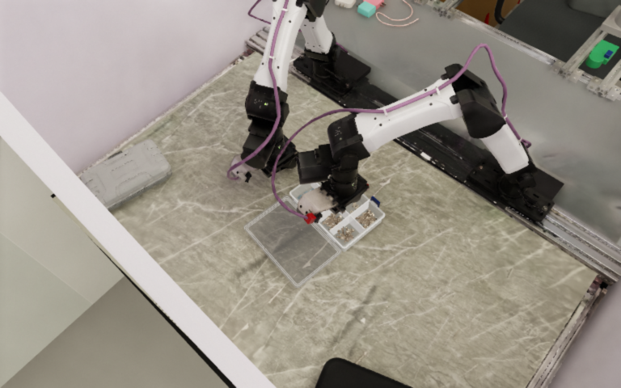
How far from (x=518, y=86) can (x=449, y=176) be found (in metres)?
0.40

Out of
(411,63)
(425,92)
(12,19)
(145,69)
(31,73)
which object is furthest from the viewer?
(411,63)

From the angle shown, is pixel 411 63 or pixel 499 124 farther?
pixel 411 63

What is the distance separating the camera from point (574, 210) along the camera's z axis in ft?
3.72

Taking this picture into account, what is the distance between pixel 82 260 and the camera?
1.64m

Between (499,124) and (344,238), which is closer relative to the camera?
(499,124)

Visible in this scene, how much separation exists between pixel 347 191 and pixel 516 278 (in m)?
0.43

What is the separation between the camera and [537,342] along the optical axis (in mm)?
974

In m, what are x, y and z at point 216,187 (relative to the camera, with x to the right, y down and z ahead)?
(-0.241, -0.016, 1.199)

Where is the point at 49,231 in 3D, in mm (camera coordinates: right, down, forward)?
(-805, 116, 1446)

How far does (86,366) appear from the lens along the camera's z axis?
1702 mm

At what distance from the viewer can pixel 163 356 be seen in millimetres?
1713

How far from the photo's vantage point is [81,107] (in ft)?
3.84

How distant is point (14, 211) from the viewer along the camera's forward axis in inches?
51.40

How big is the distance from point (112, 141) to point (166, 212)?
311 millimetres

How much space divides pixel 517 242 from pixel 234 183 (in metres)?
0.70

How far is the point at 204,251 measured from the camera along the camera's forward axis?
1.10 m
